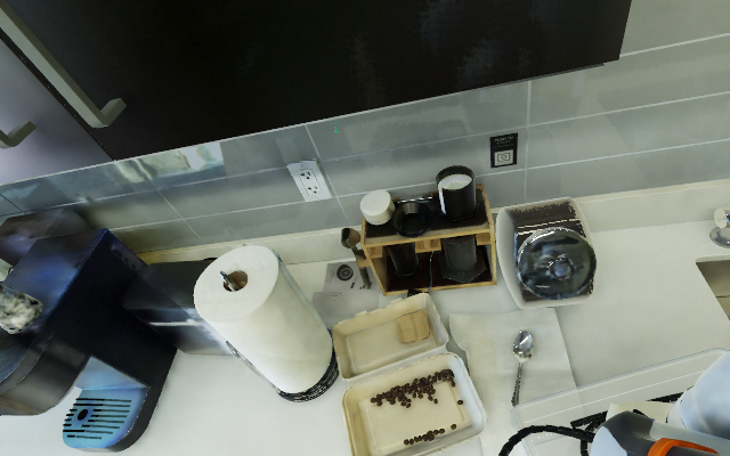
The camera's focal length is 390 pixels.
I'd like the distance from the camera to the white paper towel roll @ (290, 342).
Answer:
66.6 centimetres
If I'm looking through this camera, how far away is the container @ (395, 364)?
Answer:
75.8 centimetres
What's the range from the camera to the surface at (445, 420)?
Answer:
70.9 centimetres
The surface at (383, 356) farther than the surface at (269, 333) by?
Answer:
18.7 centimetres
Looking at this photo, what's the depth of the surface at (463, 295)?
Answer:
86.6 centimetres
